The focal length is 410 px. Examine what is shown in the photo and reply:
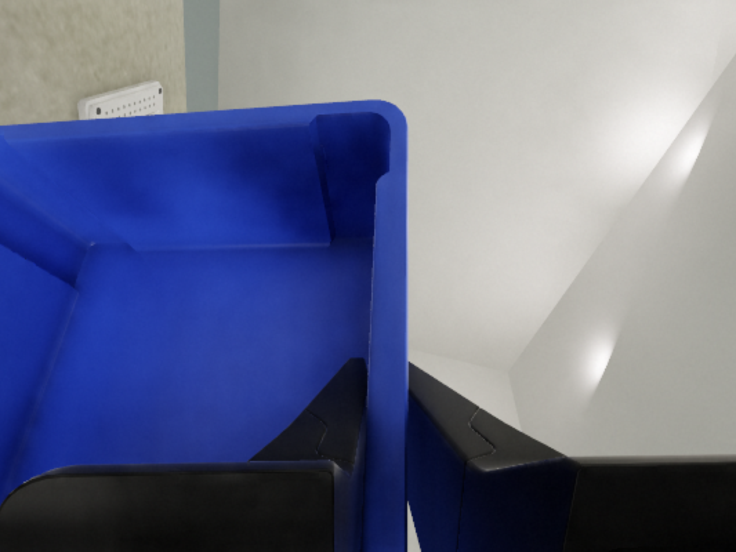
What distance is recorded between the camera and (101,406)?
141 mm

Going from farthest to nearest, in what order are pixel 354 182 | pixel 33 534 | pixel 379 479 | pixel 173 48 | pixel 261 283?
pixel 173 48 > pixel 261 283 > pixel 354 182 > pixel 379 479 > pixel 33 534

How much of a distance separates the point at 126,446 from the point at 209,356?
38mm

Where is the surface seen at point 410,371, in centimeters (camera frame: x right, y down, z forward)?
(1.0, 2.2, 9.6)

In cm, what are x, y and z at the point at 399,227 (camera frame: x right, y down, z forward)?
(0.7, -1.1, 9.2)

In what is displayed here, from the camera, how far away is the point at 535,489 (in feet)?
0.139

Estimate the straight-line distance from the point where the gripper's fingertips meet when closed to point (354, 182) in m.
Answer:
0.061

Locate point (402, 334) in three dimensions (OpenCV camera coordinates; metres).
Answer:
(0.007, 0.012, 0.082)

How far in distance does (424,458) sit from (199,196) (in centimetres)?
10.9

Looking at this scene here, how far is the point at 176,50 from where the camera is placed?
1.028ft

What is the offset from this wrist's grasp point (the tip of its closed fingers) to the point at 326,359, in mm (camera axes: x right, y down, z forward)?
(-16, 1, 30)

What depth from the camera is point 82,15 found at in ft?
0.688

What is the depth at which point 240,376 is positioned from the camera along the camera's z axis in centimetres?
14.1

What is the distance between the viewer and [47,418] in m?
0.141

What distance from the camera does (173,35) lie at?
30.4cm

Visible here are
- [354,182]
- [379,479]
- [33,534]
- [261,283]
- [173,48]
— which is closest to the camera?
[33,534]

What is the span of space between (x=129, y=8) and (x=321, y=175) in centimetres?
22.1

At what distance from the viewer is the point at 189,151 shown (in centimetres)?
11.9

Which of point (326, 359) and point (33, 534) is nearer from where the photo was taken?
point (33, 534)

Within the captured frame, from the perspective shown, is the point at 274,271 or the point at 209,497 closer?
the point at 209,497

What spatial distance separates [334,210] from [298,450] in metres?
0.098

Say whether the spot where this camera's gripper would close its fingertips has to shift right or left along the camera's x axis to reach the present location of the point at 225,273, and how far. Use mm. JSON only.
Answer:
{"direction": "left", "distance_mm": 57}

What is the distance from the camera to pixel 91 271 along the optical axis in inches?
6.52

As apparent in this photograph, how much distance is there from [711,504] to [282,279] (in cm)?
13.4

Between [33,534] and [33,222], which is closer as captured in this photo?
[33,534]

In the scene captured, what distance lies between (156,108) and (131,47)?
4.2 centimetres

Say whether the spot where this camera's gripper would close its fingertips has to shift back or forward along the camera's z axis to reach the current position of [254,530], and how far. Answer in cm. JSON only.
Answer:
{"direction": "back", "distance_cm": 7.5}
